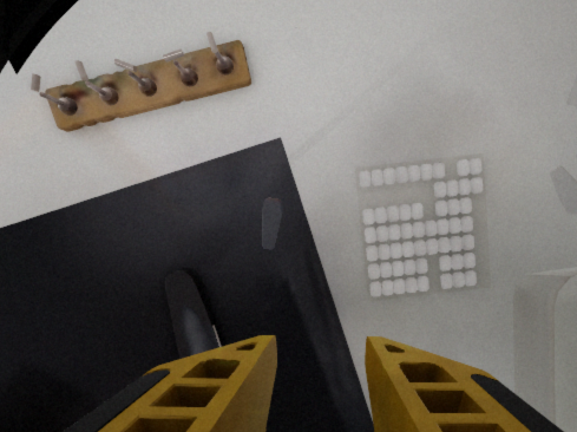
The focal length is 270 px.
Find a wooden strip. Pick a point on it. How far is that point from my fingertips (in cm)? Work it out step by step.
Where the fingertips would meet: at (319, 348), depth ~ 9.5 cm
Wooden strip: at (149, 86), depth ~ 14.8 cm
Ahead = object depth - fingertip depth = 14.8 - 9.5 = 5.3 cm
Right of the fingertips ~ -9.6 cm
Down from the fingertips ~ -12.6 cm
Total distance = sqrt(ahead**2 + right**2 + down**2) = sqrt(5.3**2 + (-9.6)**2 + (-12.6)**2) = 16.7 cm
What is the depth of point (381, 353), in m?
0.077
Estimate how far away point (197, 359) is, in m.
0.073
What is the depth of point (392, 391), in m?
0.062
